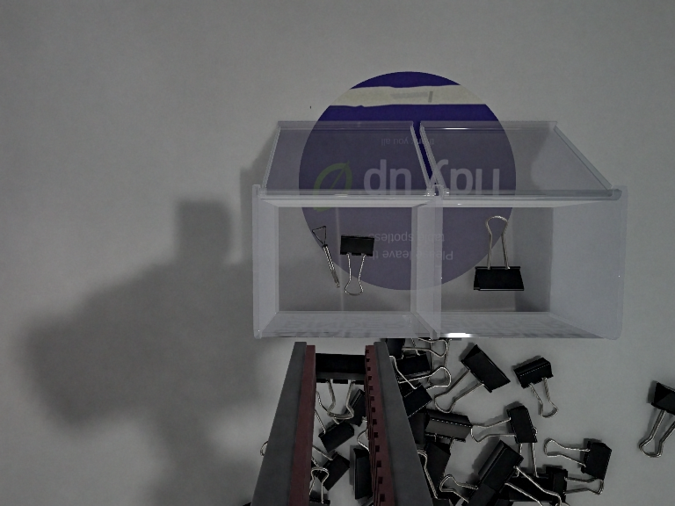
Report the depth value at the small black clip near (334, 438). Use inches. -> 8.8 inches.
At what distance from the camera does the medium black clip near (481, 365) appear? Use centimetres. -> 21.9 centimetres.
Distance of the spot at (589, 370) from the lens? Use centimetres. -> 22.6 centimetres.
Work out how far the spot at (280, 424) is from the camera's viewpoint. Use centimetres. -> 10.1 centimetres.
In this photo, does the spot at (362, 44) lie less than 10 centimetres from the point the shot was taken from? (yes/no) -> No.
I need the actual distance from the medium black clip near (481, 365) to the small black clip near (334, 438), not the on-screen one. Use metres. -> 0.096 metres.
